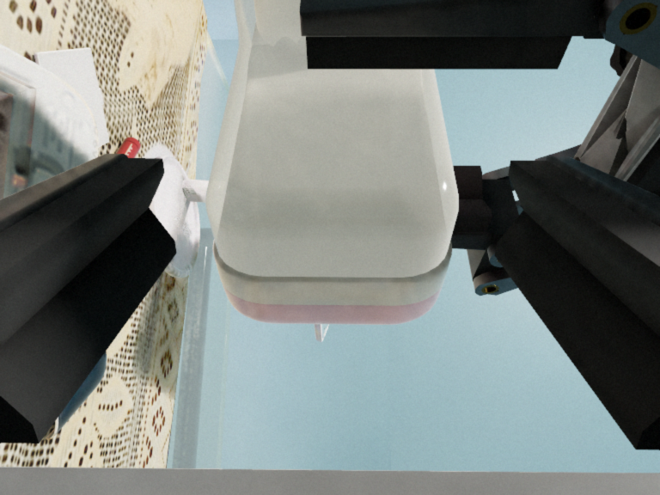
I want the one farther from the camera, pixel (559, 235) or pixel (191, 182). pixel (191, 182)
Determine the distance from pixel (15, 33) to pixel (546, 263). 0.311 meters
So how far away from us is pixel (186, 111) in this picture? 0.568 meters
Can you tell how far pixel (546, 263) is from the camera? 0.084 meters
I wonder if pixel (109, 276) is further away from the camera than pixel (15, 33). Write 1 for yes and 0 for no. 0
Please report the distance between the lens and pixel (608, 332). 0.065 meters
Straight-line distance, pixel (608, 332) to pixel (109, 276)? 0.078 meters
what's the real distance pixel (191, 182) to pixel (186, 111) 0.104 meters
